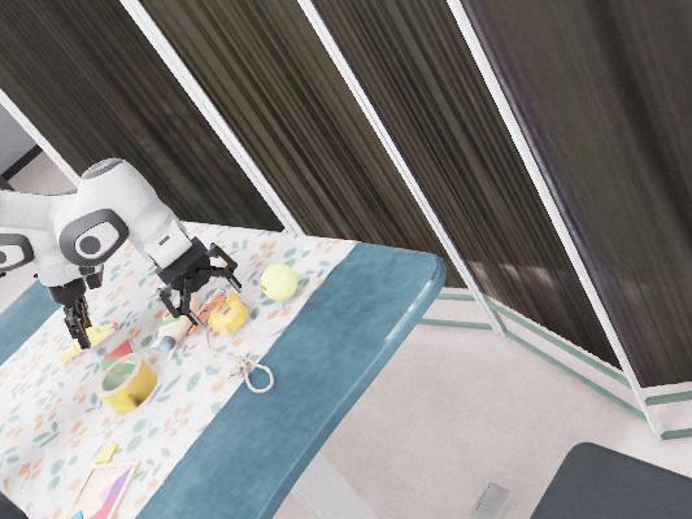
**Can you tell how far the yellow green tennis ball at 281,277 is from the camera?**
Approx. 4.3 feet.

**What depth would a depth sensor at the camera report for the yellow tape roll at 129,389?**
Approx. 4.3 feet.

**Find the depth of the colorful tangram puzzle board at 86,493.**
Approx. 4.0 feet.

**camera to the orange snack bag at 223,295 distance pls**
Approx. 4.5 feet.

